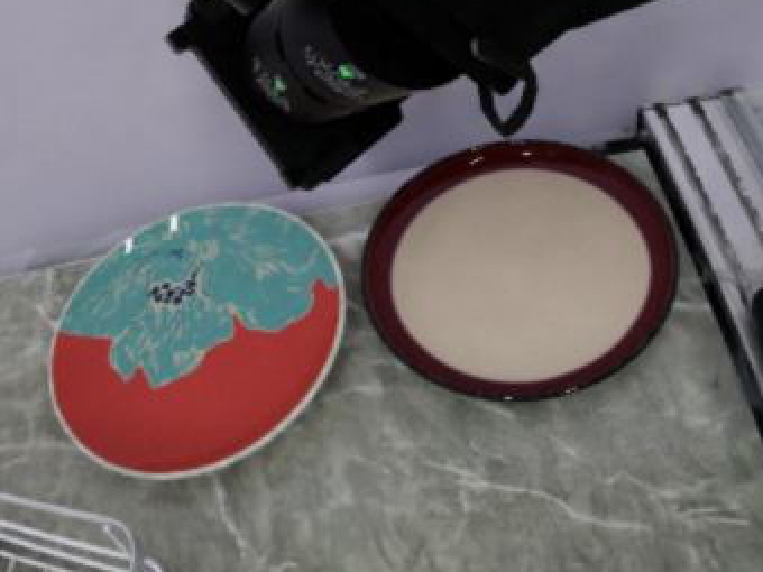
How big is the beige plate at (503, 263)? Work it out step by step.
Actual size ≈ 20.9 cm
Opposite edges: (359, 270), (679, 270)
Apparent size = 679 - 359 = 320 px
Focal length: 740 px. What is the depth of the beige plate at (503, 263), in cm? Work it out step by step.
Depth = focal length · actual size / apparent size = 740 · 20.9 / 320 = 48.3 cm
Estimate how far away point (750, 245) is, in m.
0.47
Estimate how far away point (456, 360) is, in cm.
44.2
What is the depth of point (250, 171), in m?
0.59
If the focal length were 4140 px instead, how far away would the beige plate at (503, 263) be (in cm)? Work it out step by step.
Depth = focal length · actual size / apparent size = 4140 · 20.9 / 320 = 270.4 cm
